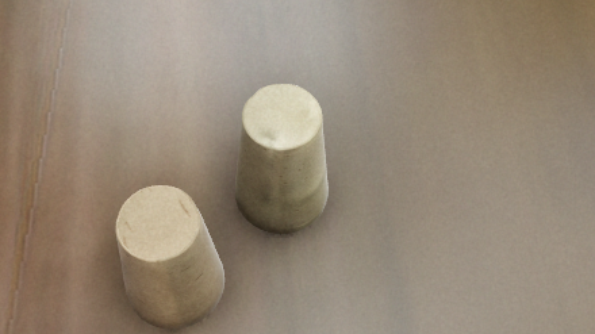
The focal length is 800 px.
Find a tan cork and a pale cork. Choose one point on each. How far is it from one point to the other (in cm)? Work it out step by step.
Tan cork: at (183, 284), depth: about 15.5 cm
Pale cork: at (295, 126), depth: about 15.6 cm
Gap in the image plane: about 3.7 cm
Depth gap = 15.6 - 15.5 = 0.1 cm
Straight-line distance = sqrt(gap in the image plane^2 + depth gap^2) = sqrt(3.7^2 + 0.1^2) = 3.7 cm
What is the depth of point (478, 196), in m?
0.185
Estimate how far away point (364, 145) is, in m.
0.192
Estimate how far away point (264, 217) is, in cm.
17.5
